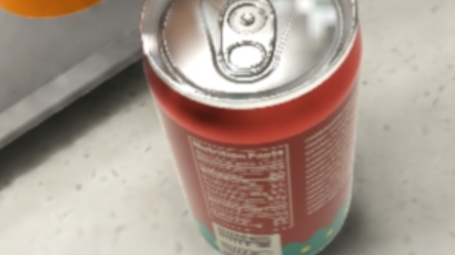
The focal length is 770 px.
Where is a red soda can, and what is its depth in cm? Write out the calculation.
Location: (254, 6)
Edge pixels: (154, 100), (358, 100)
Size in pixels = 358 - 154 = 204 px
Physical size: about 5.3 cm
Depth = focal length * physical size / size in pixels = 770 * 5.3 / 204 = 20.0 cm
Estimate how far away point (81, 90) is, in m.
0.297
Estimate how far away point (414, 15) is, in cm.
31.3
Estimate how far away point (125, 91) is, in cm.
31.6
